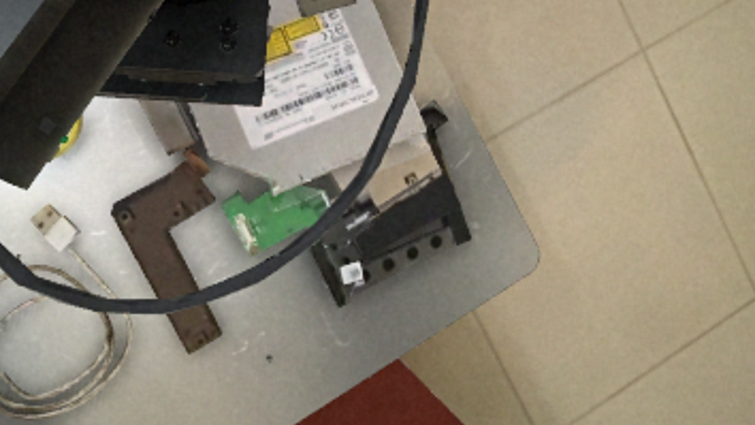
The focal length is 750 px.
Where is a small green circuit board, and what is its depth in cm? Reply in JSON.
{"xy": [250, 225], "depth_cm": 44.8}
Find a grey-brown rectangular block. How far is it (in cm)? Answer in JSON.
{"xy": [171, 129], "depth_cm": 43.6}
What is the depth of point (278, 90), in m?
0.444
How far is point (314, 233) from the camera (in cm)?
20.8
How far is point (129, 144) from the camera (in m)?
0.453
